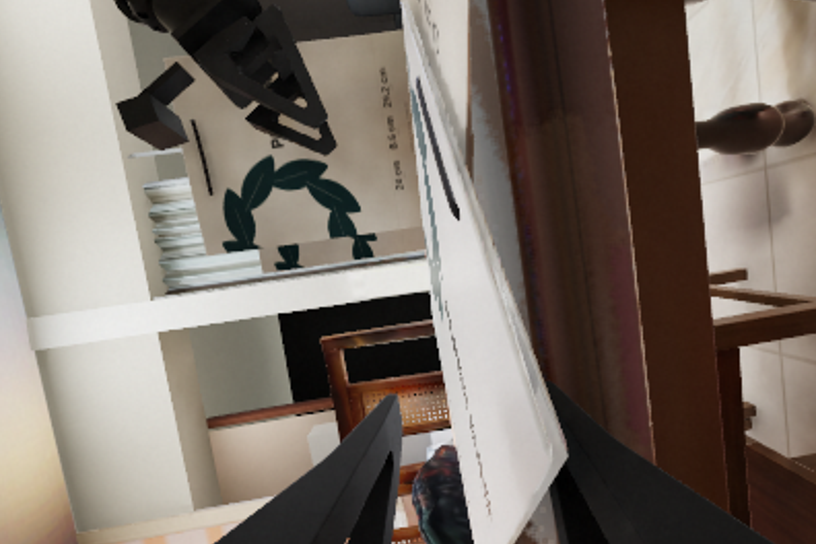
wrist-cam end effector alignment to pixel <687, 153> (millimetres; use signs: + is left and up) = -121, 43
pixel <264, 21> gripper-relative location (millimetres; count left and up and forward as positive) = 141, 114, 246
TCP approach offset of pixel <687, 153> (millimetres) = 150
